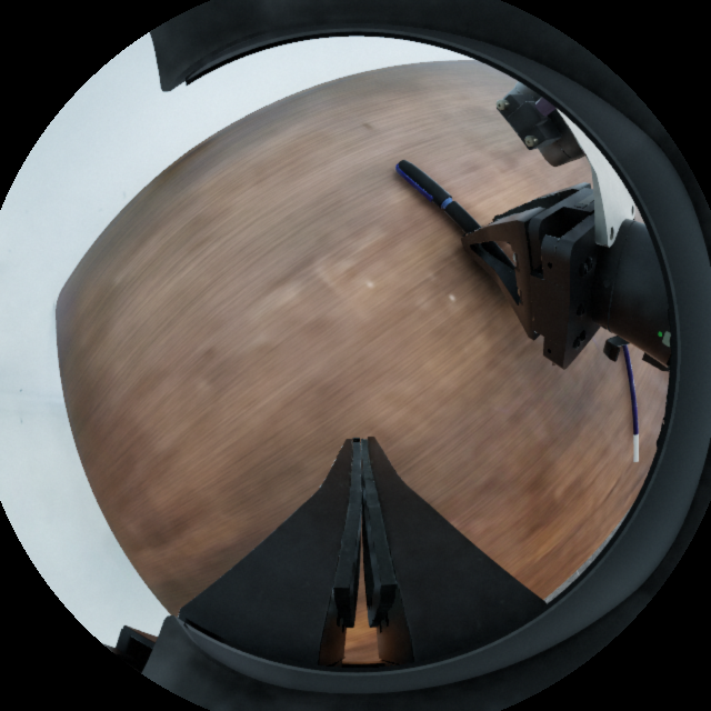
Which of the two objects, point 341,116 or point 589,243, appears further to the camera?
point 341,116

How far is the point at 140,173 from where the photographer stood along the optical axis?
195 millimetres

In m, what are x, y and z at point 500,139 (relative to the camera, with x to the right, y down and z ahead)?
(0.157, -0.234, 0.187)

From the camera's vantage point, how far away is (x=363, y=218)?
6.92 inches

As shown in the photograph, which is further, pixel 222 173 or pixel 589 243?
pixel 222 173

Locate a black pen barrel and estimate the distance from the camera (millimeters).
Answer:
[457,211], 160 millimeters

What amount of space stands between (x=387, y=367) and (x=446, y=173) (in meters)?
0.174

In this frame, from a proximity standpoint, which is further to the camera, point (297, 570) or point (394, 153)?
point (394, 153)

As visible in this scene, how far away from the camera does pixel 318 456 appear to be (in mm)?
151

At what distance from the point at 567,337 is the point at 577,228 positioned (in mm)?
45

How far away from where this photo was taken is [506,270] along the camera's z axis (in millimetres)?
139

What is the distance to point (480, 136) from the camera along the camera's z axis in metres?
0.189

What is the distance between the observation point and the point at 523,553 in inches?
5.03

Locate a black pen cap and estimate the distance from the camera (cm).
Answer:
(429,190), 16.5 cm

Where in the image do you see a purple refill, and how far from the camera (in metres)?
[636,418], 0.130 metres

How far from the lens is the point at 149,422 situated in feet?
0.532

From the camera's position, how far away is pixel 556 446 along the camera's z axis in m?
0.140

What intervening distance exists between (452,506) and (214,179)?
344 mm

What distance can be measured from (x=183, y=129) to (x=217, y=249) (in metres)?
0.210

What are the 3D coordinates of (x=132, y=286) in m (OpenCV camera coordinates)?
(-0.215, -0.067, 0.185)
